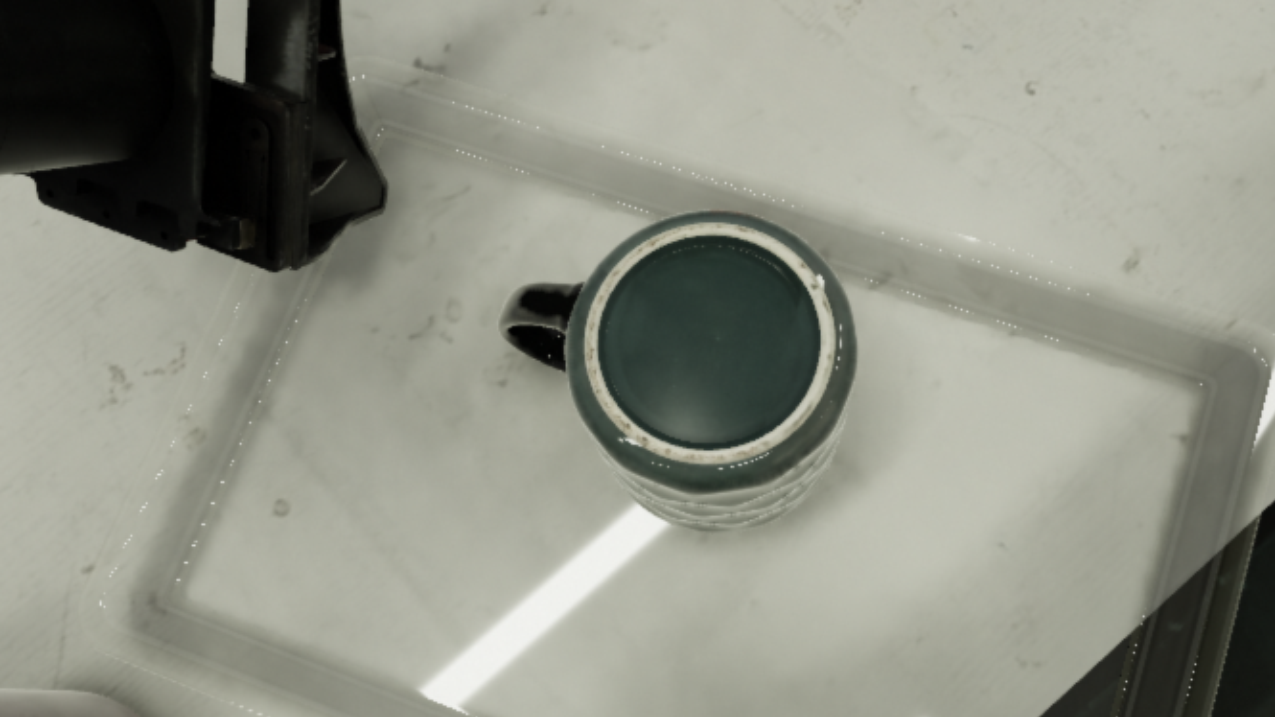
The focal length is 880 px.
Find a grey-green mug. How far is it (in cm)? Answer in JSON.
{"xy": [700, 439], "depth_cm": 24.5}
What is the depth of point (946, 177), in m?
0.352
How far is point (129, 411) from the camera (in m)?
0.350
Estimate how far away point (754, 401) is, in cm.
24.6
